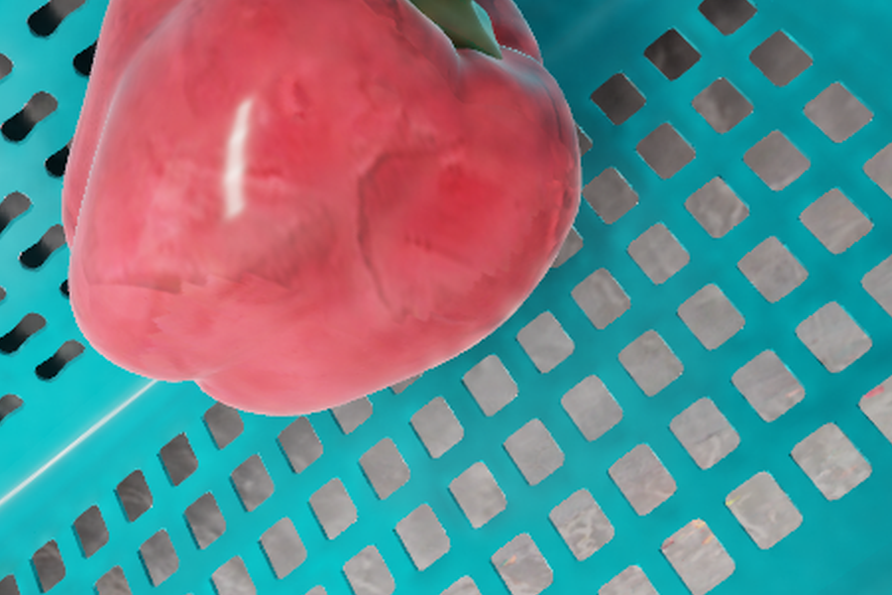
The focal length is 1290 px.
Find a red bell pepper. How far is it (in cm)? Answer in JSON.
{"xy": [387, 235], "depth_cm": 15.7}
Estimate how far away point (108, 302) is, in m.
0.166
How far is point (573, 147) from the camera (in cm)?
16.5
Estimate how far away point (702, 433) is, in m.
0.295
